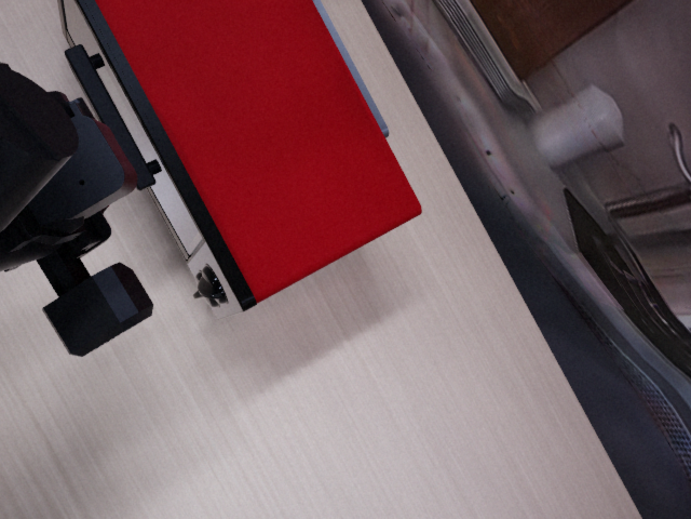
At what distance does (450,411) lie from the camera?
86.8 centimetres

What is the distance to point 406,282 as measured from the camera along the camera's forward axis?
2.859 feet

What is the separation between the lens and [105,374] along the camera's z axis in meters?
0.775

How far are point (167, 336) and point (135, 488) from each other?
0.151m

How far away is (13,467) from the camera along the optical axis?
743mm

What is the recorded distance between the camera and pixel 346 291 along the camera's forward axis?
85.1cm

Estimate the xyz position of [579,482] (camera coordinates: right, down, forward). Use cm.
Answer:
(26.7, 25.5, 90.0)

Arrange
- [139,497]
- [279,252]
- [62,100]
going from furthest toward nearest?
[139,497] → [279,252] → [62,100]

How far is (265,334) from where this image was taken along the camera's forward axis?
0.822 m

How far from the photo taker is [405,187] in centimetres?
67.9

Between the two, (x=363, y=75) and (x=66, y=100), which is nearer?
(x=66, y=100)

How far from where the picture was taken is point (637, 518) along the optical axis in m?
0.915

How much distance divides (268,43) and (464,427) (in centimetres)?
46.7

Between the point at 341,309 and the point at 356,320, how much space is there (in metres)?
0.021

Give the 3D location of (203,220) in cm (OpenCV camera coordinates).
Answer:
(-11.3, -3.1, 62.5)

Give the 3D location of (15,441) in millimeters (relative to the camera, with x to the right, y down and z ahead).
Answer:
(-315, 174, 746)

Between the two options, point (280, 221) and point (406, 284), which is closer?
point (280, 221)

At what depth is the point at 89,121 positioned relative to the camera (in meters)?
0.438

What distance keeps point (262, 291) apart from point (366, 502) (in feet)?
1.039

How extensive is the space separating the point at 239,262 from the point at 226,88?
144mm

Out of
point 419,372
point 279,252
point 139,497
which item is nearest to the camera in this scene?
point 279,252

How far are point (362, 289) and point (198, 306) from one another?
0.584 ft
